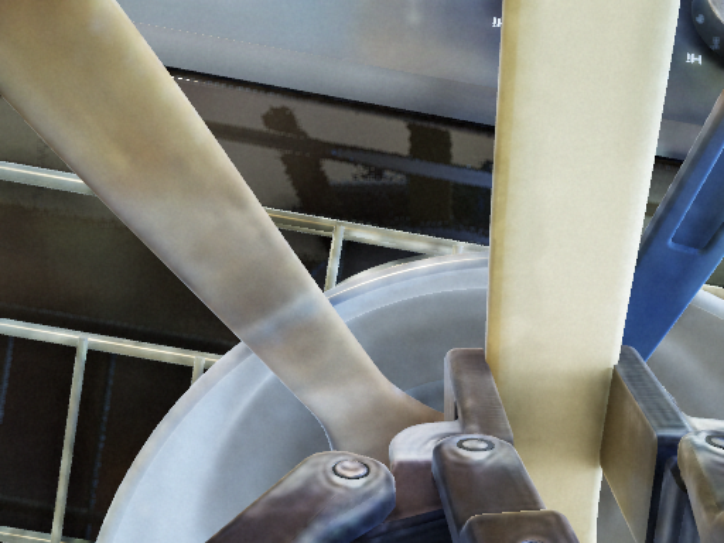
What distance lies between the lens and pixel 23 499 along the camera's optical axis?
342mm

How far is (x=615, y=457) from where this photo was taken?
15.3cm

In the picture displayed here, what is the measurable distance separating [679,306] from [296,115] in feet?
0.61

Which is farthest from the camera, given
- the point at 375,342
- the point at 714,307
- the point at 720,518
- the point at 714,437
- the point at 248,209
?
the point at 375,342

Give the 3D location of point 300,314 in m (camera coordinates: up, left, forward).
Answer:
(-0.009, 0.012, 0.174)

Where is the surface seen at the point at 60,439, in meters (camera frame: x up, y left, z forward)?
(-0.066, 0.118, 0.340)

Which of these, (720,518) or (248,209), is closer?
(720,518)

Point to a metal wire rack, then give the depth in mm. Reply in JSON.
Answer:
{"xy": [166, 352], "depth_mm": 318}

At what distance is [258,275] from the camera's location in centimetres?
16.2

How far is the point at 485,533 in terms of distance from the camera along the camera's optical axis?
0.321 feet

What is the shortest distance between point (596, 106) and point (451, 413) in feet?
0.20

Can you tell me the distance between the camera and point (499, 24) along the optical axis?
0.34 metres

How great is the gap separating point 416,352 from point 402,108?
0.303 ft

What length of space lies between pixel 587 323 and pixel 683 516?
3.8 centimetres

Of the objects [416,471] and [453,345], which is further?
[453,345]

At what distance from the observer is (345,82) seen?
0.32 meters

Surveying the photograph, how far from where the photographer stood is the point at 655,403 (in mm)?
141

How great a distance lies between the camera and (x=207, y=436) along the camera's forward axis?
220 mm
